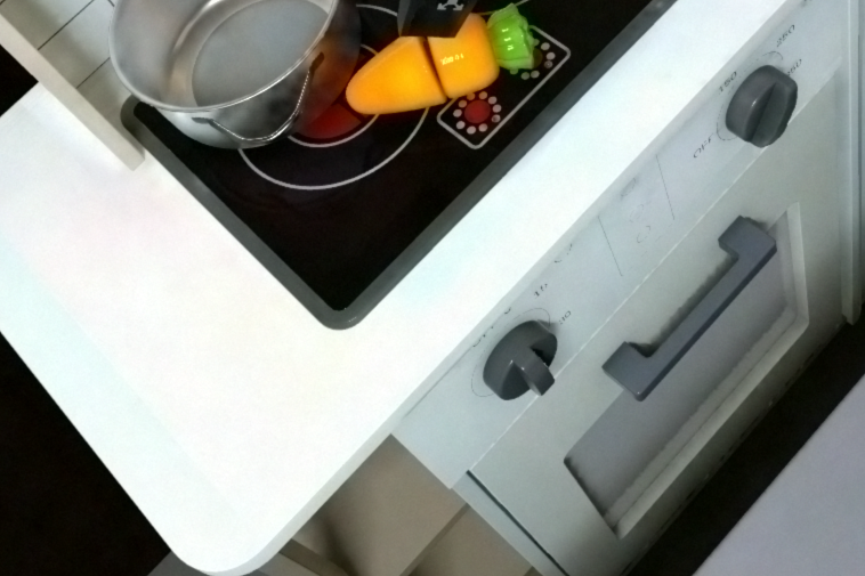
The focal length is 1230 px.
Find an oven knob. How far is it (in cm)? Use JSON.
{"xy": [773, 107], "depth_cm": 60.7}
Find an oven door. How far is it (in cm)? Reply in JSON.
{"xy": [651, 447], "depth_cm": 85.9}
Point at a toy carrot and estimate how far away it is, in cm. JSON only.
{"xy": [409, 76], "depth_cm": 56.0}
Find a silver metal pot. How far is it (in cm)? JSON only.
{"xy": [209, 56], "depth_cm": 64.3}
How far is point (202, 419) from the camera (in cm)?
54.3
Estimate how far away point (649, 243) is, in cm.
63.5
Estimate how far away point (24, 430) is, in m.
1.21
